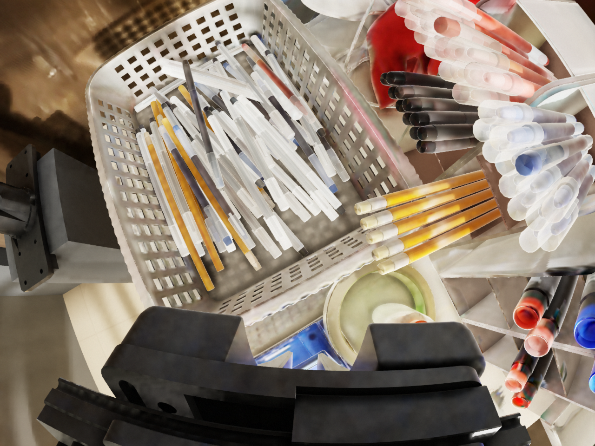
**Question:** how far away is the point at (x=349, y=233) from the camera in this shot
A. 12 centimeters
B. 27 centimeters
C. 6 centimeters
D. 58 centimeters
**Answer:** B

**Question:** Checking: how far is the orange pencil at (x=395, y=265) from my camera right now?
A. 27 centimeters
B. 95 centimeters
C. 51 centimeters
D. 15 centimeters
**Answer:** D

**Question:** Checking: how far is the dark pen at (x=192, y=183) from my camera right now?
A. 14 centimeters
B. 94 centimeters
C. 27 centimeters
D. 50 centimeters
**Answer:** C

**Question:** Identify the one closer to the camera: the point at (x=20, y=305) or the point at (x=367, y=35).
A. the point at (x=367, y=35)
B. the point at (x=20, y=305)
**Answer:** A

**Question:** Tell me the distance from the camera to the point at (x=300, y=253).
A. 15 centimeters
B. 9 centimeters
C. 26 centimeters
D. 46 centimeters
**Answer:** C

